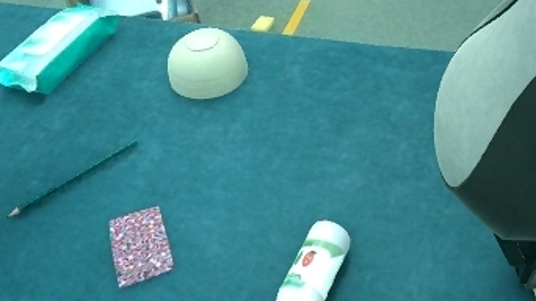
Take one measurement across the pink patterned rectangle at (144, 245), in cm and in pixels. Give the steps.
Physical size ≈ 5.7 cm
Edge pixels: (113, 254), (167, 240)
Apparent size = √((167 - 113)² + (254 - 240)²) = 56 px
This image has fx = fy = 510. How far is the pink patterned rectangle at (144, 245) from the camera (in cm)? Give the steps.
Distance = focal length × physical size / apparent size = 510 × 5.7 / 56 = 51.9 cm
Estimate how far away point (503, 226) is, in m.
0.198
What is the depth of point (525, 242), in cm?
41.5
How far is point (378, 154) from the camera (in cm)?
57.3
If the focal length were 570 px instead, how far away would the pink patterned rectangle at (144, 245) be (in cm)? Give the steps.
Distance = focal length × physical size / apparent size = 570 × 5.7 / 56 = 58.0 cm
